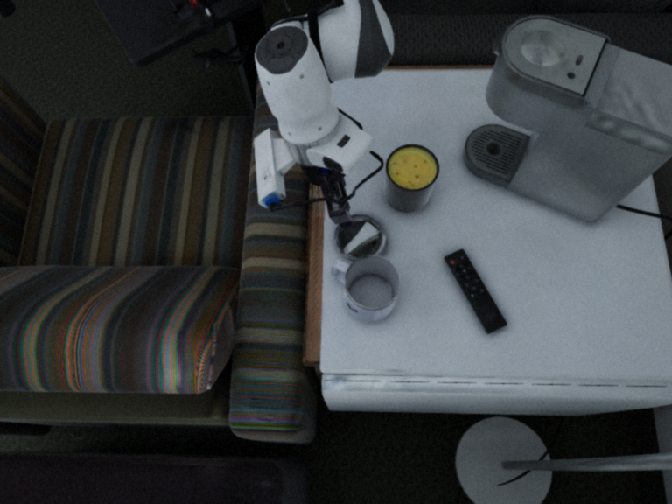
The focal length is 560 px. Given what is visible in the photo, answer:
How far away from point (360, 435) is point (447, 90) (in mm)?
948

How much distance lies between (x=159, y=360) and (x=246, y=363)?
0.167m

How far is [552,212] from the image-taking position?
1043 millimetres

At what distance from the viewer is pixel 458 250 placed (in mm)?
1006

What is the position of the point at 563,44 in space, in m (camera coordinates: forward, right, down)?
(0.794, 0.313, -0.287)

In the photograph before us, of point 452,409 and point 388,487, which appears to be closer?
point 452,409

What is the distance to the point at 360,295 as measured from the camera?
38.95 inches

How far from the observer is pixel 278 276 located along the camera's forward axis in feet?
3.478

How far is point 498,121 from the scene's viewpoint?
1.107m

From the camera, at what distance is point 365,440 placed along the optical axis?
1562 millimetres

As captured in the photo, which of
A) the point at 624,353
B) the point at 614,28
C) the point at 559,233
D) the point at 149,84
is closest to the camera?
the point at 624,353

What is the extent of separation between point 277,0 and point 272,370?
1563 millimetres

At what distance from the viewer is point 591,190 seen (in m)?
0.939

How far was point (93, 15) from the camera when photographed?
2063 mm

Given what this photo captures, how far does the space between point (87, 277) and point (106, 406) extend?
0.829ft

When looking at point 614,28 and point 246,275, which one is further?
point 614,28

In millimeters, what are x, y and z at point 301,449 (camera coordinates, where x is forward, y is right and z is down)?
(1556, -96, 546)
